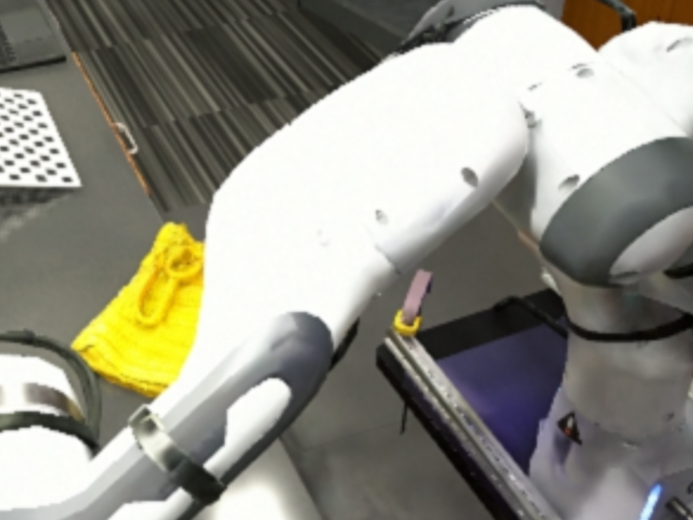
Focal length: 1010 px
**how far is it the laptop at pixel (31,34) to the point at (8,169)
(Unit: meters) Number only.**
0.49

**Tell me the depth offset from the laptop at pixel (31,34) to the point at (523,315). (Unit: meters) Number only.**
-0.37

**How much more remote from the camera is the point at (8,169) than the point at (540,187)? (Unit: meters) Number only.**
0.78

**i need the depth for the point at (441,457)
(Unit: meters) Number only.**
2.29

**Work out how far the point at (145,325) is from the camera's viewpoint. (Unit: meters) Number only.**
1.19

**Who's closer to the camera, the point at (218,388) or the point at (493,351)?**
point at (218,388)

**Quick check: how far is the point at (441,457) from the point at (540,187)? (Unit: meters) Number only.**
1.74

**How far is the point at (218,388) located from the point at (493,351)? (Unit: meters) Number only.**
0.84

